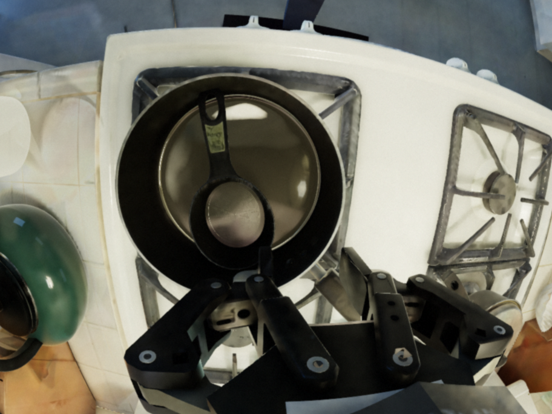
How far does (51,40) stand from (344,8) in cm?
153.5

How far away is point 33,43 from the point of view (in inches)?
37.78

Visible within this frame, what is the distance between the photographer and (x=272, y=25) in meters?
1.054

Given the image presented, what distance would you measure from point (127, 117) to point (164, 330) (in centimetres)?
29.0

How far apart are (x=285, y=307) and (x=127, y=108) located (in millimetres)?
304

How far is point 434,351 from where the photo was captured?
76 mm

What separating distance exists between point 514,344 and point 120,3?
1.937 metres

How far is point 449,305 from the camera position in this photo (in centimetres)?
9.7

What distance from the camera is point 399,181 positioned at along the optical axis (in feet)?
1.077

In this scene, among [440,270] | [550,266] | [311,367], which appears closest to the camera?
[311,367]

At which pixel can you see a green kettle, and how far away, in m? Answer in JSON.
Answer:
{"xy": [52, 292], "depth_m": 0.245}

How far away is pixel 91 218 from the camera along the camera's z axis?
307 mm

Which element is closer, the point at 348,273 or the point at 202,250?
the point at 348,273

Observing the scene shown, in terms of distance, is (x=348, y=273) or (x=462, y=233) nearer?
(x=348, y=273)

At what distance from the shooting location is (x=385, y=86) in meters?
0.296

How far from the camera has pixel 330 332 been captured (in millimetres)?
89

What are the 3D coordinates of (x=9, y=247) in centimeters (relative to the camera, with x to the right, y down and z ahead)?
(-30.9, 4.9, 22.0)

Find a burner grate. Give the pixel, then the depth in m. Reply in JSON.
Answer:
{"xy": [499, 121], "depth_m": 0.305}

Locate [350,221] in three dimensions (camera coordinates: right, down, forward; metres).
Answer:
(0.091, 0.018, 0.338)
